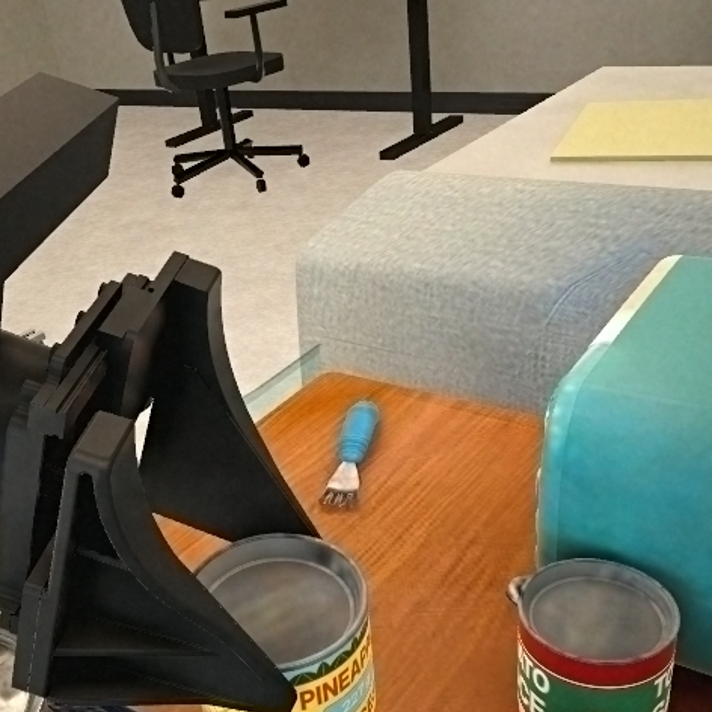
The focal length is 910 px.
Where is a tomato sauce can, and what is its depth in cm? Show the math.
Pixel: (592, 617)
Edges: (517, 682), (672, 669)
Span in the image = √((672 - 517)² + (682 - 669)²) = 156 px
Actual span ≈ 6.5 cm
Distance from the camera = focal length · actual span / span in the image = 910 · 6.5 / 156 = 37.9 cm
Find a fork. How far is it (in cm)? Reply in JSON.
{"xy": [359, 430], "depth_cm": 66.2}
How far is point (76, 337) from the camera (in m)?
0.25
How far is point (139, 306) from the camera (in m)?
0.27
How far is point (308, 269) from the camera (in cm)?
87.2
